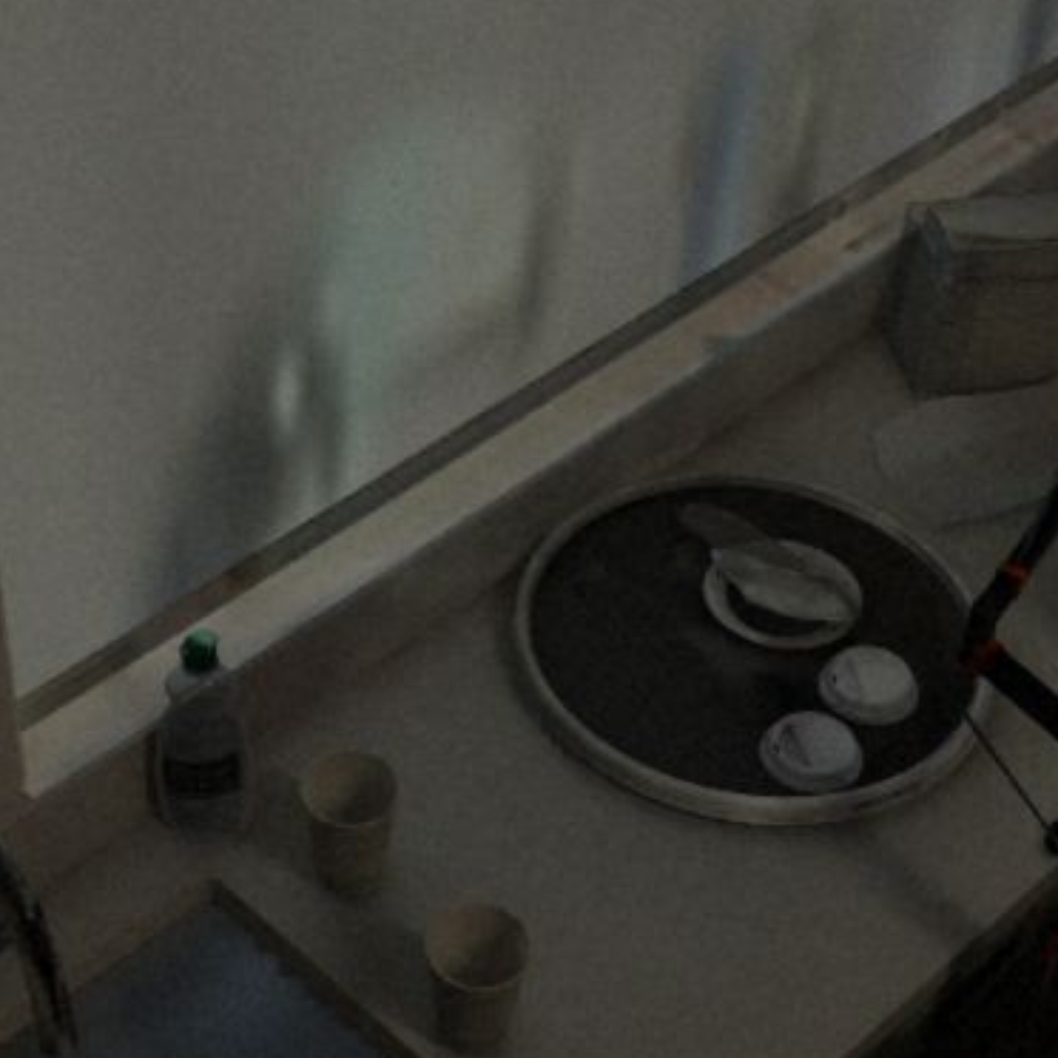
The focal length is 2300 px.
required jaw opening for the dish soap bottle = 0.08 metres.
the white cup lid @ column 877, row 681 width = 0.09 metres.
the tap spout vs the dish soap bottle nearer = The tap spout.
